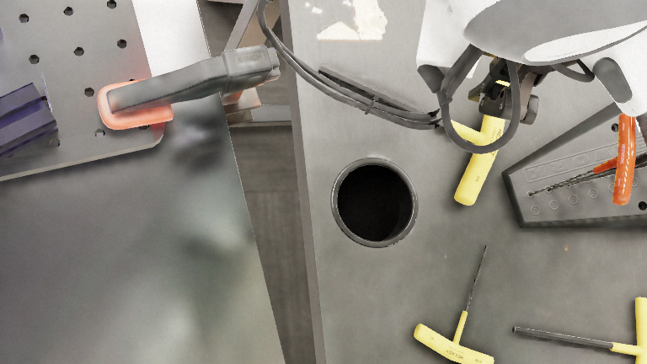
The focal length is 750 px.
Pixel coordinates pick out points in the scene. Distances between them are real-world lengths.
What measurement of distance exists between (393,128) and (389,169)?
0.040 m

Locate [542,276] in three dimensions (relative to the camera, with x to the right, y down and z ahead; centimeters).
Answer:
(20.9, 9.1, 72.2)

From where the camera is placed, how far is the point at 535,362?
0.703m

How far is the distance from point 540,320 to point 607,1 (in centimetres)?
43.5

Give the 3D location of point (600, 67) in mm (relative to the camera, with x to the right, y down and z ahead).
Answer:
(173, -71, 470)

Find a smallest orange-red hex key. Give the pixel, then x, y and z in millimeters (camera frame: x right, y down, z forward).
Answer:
(628,131), at (242, -40, 597)

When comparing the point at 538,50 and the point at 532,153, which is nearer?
the point at 538,50

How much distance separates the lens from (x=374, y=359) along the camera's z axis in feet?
2.173

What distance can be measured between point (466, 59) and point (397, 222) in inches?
11.92

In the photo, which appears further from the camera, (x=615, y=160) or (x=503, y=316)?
(x=503, y=316)

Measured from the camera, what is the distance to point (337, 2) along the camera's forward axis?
2.355 feet

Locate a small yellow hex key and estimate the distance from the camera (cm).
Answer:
(460, 355), 67.2 cm

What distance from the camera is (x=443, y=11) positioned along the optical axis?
1.566 feet

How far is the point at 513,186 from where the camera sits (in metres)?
0.718

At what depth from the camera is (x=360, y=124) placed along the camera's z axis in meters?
0.701

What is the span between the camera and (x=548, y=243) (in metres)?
0.731

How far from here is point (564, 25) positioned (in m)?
0.347

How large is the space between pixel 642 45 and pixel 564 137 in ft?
0.967

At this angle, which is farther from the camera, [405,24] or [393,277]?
[405,24]
